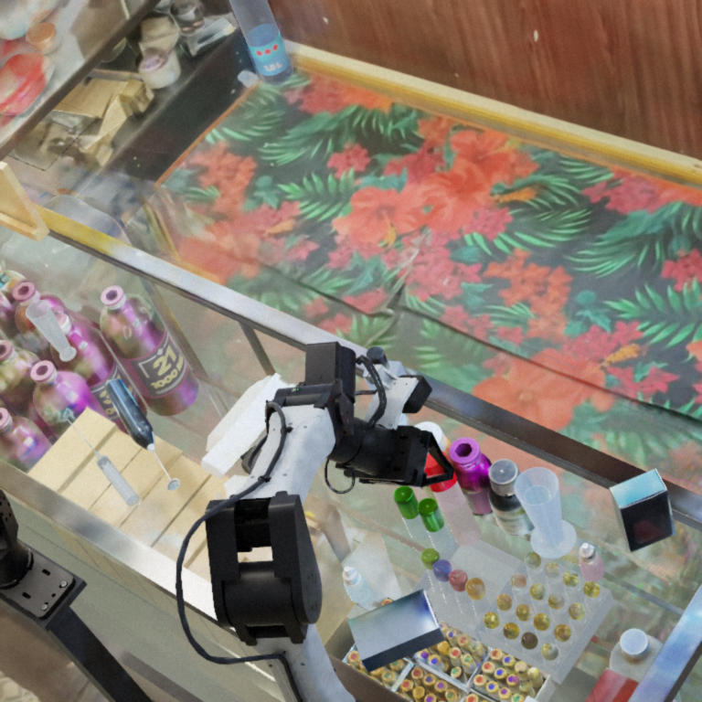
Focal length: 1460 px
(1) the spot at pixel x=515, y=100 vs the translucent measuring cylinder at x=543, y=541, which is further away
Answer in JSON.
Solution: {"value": "spot at pixel x=515, y=100"}
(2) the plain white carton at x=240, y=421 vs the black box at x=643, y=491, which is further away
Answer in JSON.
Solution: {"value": "plain white carton"}
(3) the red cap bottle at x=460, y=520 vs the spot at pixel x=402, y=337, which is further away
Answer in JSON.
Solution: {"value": "spot at pixel x=402, y=337"}
